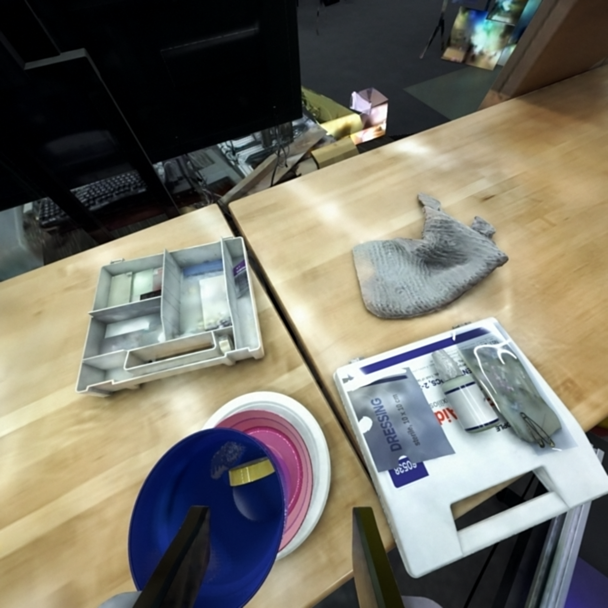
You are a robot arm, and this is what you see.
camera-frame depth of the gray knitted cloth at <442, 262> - 39.7 centimeters
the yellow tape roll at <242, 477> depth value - 23.8 centimeters
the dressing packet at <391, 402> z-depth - 29.3 centimeters
